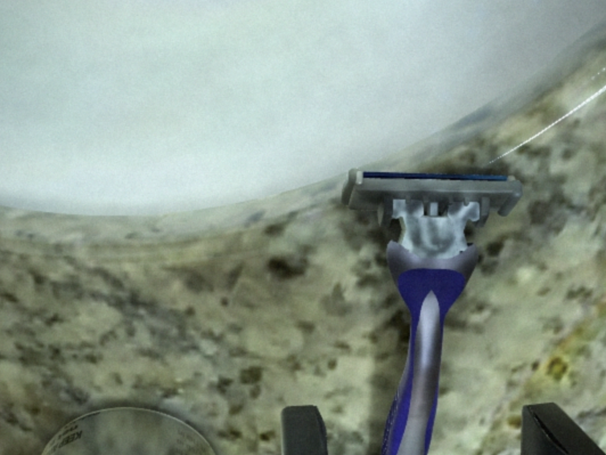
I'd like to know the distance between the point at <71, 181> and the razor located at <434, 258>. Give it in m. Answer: distance from the point at <71, 181> to the razor located at <434, 258> is roughly 0.110 meters
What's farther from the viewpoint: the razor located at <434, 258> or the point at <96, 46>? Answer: Measured from the camera, the farther of the razor located at <434, 258> and the point at <96, 46> is the point at <96, 46>.
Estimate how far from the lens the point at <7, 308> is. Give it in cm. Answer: The depth of the point at <7, 308> is 20.7 centimeters.
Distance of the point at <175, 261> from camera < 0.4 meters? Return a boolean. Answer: True
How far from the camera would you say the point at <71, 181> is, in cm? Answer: The depth of the point at <71, 181> is 23.5 centimeters.
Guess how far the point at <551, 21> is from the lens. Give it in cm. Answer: In camera coordinates, the point at <551, 21> has a depth of 22.9 centimeters.
